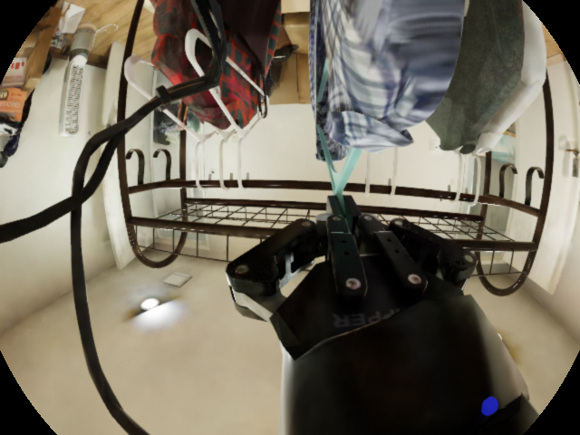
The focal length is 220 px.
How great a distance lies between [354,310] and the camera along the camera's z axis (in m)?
0.071

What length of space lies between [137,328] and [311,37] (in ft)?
6.403

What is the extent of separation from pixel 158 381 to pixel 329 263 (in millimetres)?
1457

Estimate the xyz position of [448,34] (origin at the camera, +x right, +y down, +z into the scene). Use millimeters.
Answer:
(35, -40, 27)

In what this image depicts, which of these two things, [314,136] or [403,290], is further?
[314,136]

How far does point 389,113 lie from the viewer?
61mm

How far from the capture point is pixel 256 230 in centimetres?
31.6

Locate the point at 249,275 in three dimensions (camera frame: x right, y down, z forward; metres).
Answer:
(-0.016, 0.023, 0.086)

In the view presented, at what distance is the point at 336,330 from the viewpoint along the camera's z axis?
0.209 feet

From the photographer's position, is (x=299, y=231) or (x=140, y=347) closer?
(x=299, y=231)

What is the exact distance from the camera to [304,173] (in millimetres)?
2089

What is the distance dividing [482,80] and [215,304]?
6.599 ft

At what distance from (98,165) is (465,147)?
0.485m

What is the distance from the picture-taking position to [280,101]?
181.4 cm

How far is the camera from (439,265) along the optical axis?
0.094m

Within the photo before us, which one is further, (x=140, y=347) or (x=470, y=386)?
(x=140, y=347)

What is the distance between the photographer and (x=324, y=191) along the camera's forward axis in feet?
6.883
